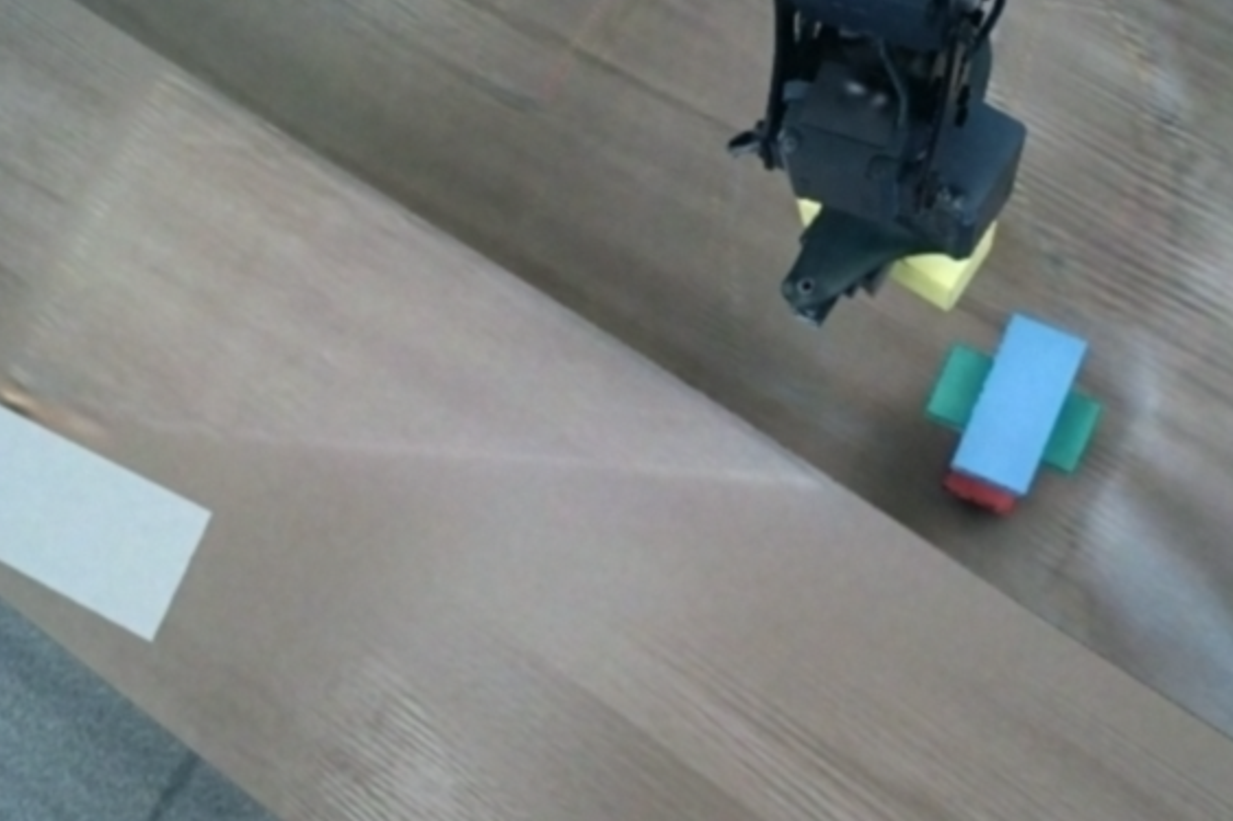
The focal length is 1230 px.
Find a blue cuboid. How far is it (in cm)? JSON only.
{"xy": [1017, 375], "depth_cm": 44.4}
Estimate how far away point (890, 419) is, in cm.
53.5
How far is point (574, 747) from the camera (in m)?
0.409
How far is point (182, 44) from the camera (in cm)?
61.7
